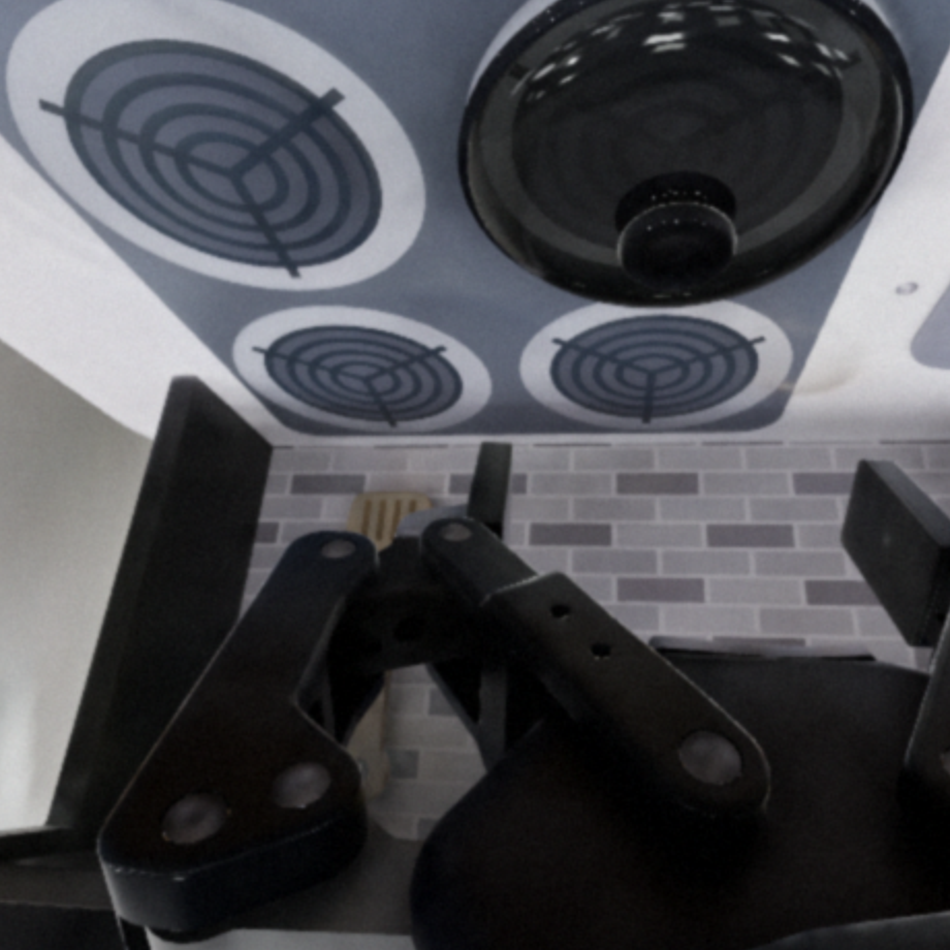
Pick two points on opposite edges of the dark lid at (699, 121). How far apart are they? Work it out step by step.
Physical size ~ 10.9 cm
Edge pixels: (483, 230), (887, 28)
Size in pixels = sqrt((887 - 483)**2 + (230 - 28)**2) = 452 px
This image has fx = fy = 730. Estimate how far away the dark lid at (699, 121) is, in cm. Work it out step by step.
Distance from the camera = focal length * physical size / size in pixels = 730 * 10.9 / 452 = 17.6 cm
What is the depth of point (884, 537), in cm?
14.5
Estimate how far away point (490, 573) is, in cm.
10.5
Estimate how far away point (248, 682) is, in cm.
8.4
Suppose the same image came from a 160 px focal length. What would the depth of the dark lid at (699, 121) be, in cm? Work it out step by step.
Distance from the camera = focal length * physical size / size in pixels = 160 * 10.9 / 452 = 3.9 cm
